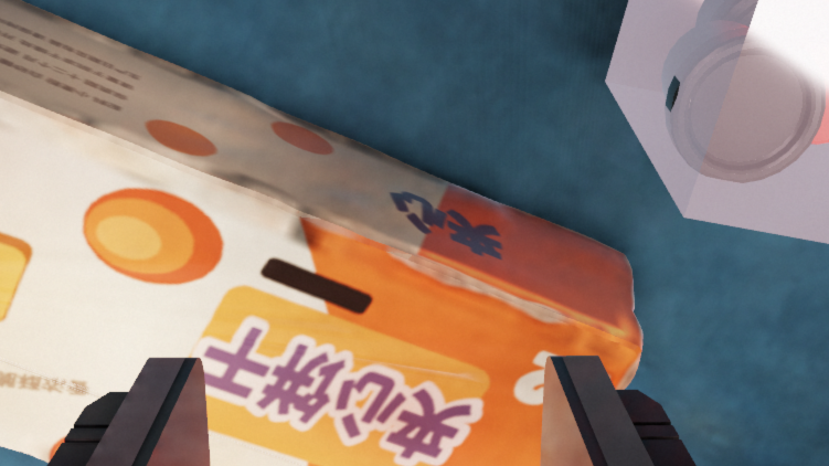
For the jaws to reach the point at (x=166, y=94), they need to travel 50 millimetres to the left, 28 millimetres up and 122 millimetres forward.
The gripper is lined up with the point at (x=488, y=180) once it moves 28 millimetres to the right and 2 millimetres up.
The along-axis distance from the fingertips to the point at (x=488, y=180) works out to 148 millimetres.
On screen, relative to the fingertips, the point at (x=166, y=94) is higher.
